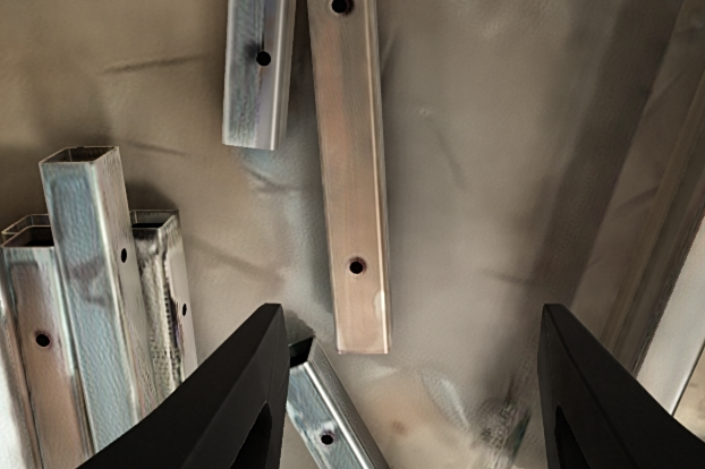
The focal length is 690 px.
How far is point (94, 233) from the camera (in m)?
0.177
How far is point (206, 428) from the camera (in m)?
0.074
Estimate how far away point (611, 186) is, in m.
0.197
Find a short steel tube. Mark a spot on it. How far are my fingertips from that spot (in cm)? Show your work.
Where the fingertips would meet: at (412, 332), depth ≈ 11.1 cm
Short steel tube: at (357, 192), depth ≈ 18.5 cm
Ahead = object depth − fingertip depth = 18.5 − 11.1 = 7.4 cm
Right of the fingertips ≈ -1.2 cm
Down from the fingertips ≈ -1.8 cm
Total distance = √(ahead² + right² + down²) = √(7.4² + (-1.2)² + (-1.8)²) = 7.7 cm
